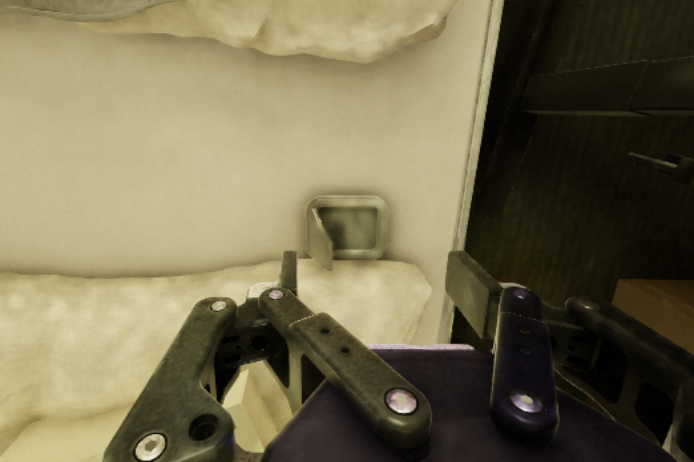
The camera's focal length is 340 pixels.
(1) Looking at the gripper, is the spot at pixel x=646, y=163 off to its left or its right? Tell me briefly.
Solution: For the spot at pixel x=646, y=163, it's right.
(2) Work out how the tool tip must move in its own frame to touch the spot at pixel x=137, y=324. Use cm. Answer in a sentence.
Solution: Shift 12.7 cm to the left, 4.2 cm down and 0.7 cm forward.
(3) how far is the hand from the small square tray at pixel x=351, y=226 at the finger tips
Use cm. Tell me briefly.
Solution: 5.2 cm in a straight line.
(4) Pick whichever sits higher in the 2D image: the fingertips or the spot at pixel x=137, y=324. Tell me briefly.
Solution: The fingertips are higher in the 2D image.
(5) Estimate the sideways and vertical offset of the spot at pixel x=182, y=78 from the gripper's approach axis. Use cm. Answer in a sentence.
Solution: It's 10.5 cm to the left and 9.1 cm up in the gripper's frame.
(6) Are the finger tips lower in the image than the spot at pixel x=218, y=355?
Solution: No.
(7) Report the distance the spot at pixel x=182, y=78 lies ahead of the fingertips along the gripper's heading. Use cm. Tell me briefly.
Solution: Close to 5.6 cm.
